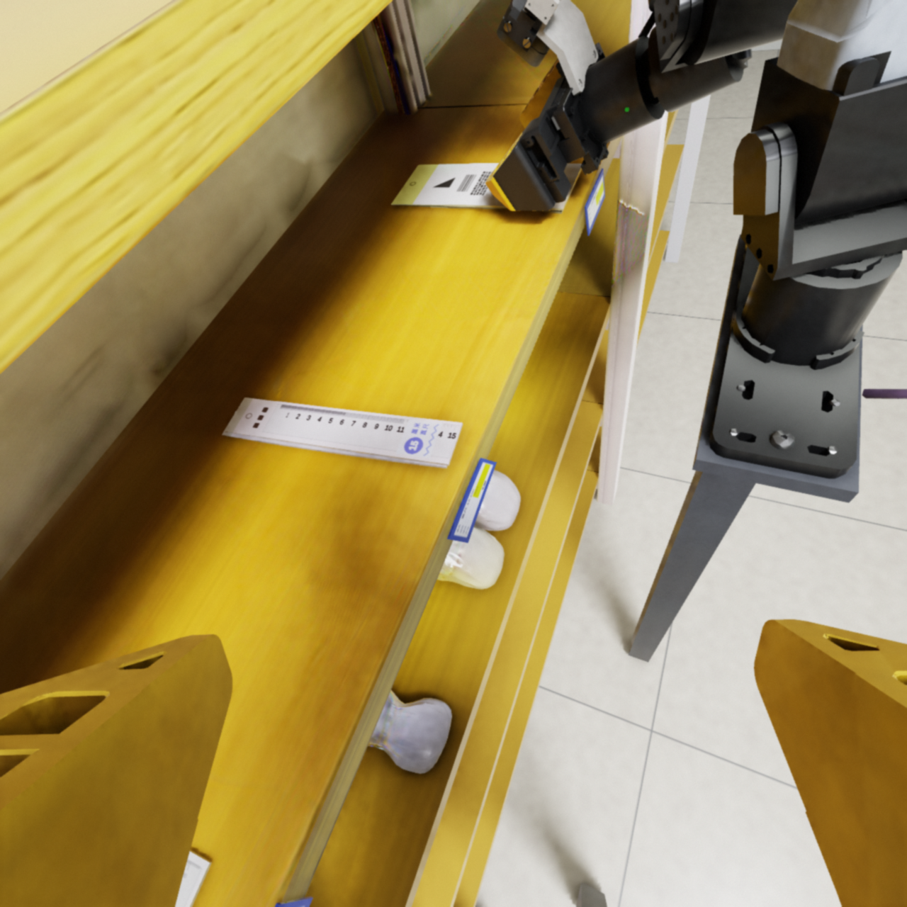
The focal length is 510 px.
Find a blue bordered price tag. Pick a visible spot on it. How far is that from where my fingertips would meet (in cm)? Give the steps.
Where the fingertips would meet: pixel (487, 644), depth ≈ 9.2 cm
Blue bordered price tag: pixel (457, 532), depth ≈ 34.0 cm
Ahead = object depth − fingertip depth = 34.0 − 9.2 = 24.8 cm
Right of the fingertips ≈ -0.4 cm
Down from the fingertips ≈ 1.8 cm
Distance = √(ahead² + right² + down²) = √(24.8² + (-0.4)² + 1.8²) = 24.9 cm
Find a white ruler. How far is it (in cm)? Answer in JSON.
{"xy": [414, 439], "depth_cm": 36.0}
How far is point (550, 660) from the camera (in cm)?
115.2
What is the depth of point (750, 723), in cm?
101.4
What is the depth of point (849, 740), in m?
0.069
